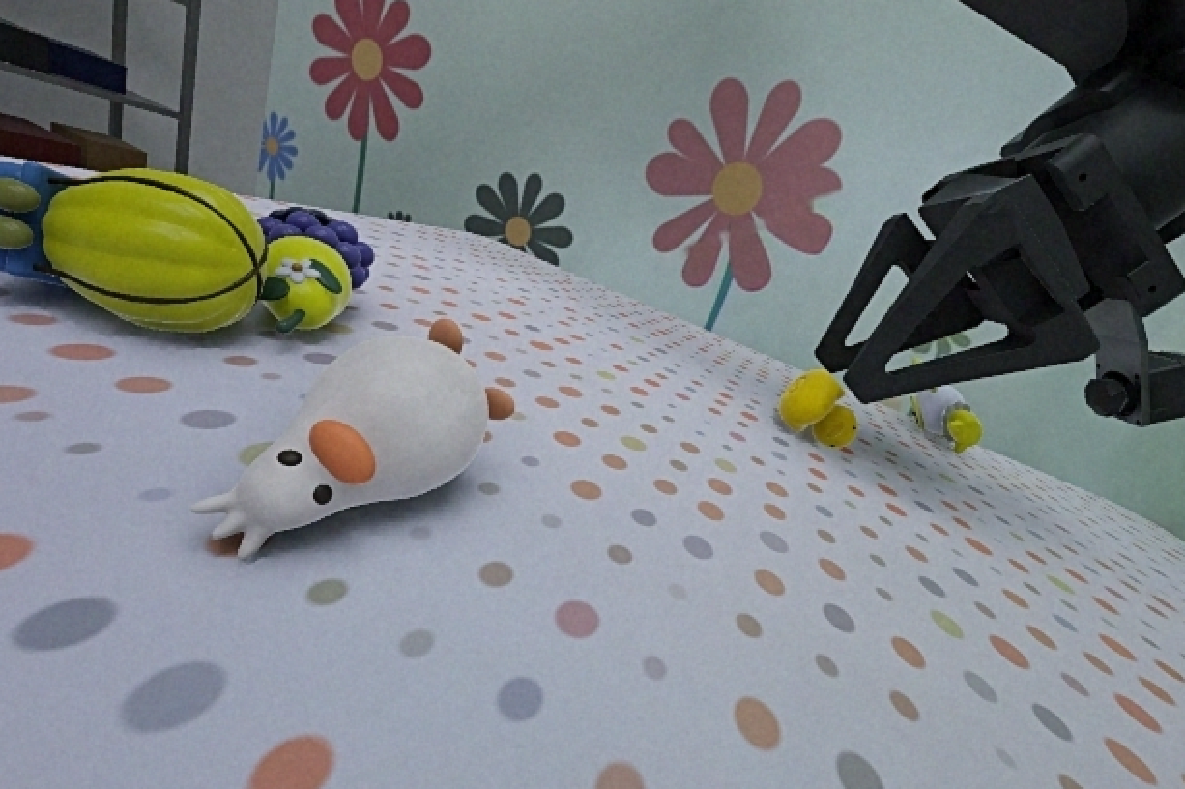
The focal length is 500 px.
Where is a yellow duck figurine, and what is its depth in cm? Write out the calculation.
Location: (818, 393)
Endpoints: (792, 382), (850, 440)
Size in pixels = √((850 − 792)² + (440 − 382)²) = 82 px
True size ≈ 3.7 cm
Depth = focal length × true size / size in pixels = 500 × 3.7 / 82 = 22.6 cm
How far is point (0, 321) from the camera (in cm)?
9.3
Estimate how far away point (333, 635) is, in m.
0.062
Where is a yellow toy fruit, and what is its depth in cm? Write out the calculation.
Location: (171, 219)
Endpoints: (108, 310), (132, 168)
Size in pixels = √((132 − 108)² + (310 − 168)²) = 144 px
True size ≈ 2.9 cm
Depth = focal length × true size / size in pixels = 500 × 2.9 / 144 = 10.1 cm
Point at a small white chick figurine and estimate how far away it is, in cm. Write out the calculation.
Location: (430, 409)
Endpoints: (306, 394), (386, 500)
Size in pixels = √((386 − 306)² + (500 − 394)²) = 133 px
True size ≈ 2.0 cm
Depth = focal length × true size / size in pixels = 500 × 2.0 / 133 = 7.5 cm
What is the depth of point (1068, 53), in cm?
19.8
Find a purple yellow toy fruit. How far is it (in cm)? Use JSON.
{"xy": [319, 246], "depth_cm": 13.9}
